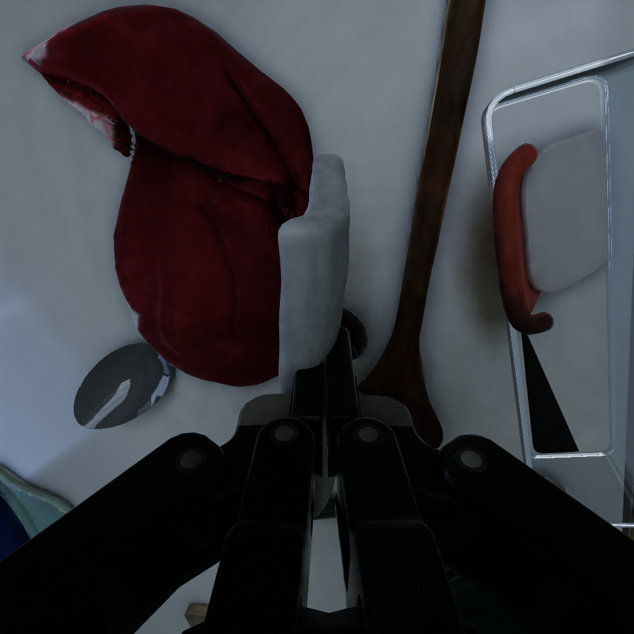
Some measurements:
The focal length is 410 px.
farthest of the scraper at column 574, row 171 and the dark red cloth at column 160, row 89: The dark red cloth
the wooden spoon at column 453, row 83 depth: 0.187 m
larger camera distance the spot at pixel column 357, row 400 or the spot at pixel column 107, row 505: The spot at pixel column 357, row 400
